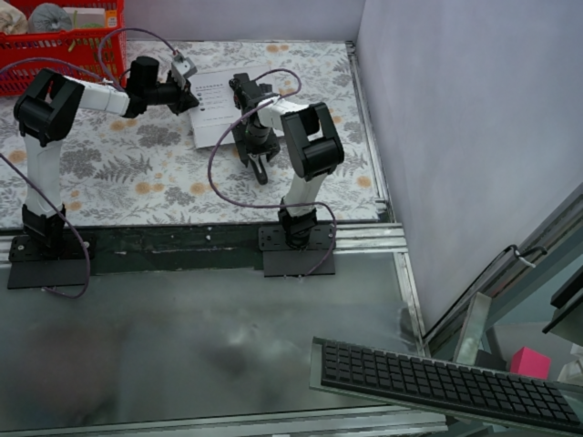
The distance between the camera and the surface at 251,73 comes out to 1.52 metres.
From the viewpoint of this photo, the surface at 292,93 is 1.10 metres away.
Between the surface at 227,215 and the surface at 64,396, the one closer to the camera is the surface at 64,396.
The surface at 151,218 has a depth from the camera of 1.31 metres.
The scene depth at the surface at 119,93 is 1.15 metres.
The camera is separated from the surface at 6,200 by 1.30 metres.
